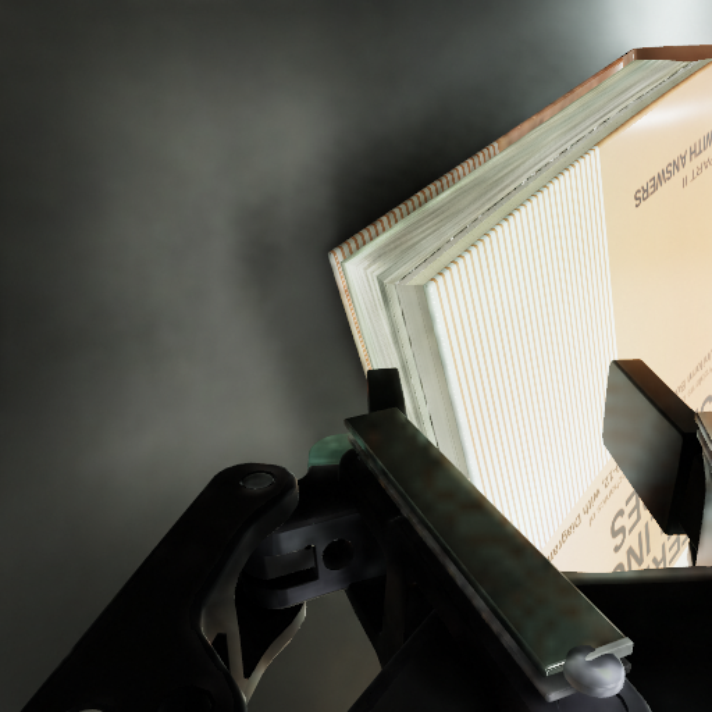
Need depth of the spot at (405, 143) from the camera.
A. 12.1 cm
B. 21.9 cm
B.
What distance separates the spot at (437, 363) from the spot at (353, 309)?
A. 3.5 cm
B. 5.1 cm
A.
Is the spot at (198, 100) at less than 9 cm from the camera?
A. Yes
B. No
B.
